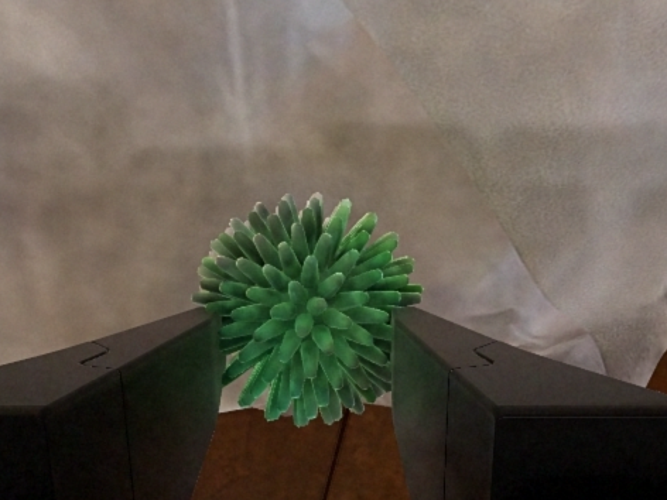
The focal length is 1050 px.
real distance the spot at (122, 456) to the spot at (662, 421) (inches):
2.4
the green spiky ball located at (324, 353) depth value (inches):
6.5
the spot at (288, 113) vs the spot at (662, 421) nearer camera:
spot at (662, 421)
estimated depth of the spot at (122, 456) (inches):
4.7
